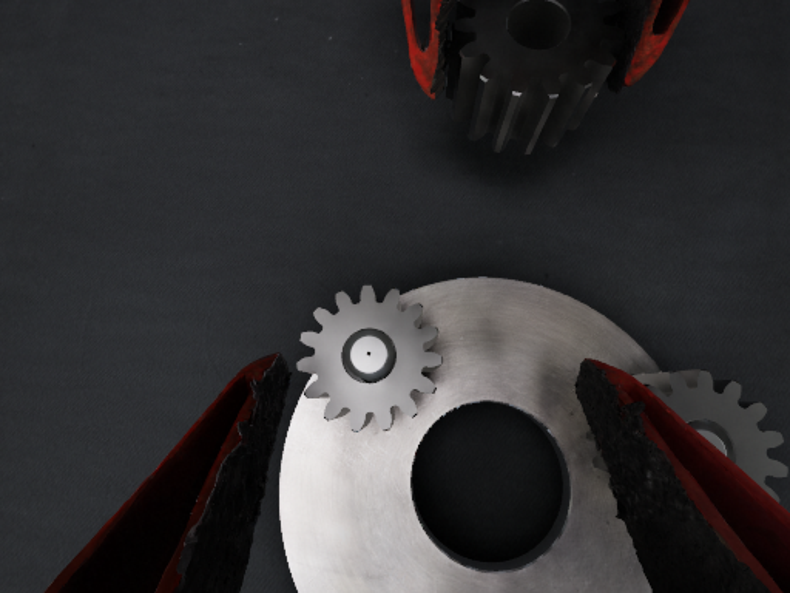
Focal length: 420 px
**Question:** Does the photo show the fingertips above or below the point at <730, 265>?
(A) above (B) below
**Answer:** B

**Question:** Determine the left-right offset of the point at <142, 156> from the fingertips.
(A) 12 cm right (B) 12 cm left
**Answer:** B

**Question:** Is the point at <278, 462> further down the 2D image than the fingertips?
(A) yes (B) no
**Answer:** A

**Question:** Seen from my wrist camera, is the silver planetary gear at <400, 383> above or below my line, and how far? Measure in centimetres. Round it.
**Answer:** 1 cm down.

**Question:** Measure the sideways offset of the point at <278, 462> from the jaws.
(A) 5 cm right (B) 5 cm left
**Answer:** B

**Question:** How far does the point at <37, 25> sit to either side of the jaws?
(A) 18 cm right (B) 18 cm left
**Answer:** B

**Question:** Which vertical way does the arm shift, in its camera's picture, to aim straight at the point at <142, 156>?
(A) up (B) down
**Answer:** A

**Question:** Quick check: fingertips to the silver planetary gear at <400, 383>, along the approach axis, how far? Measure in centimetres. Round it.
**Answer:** 1 cm.

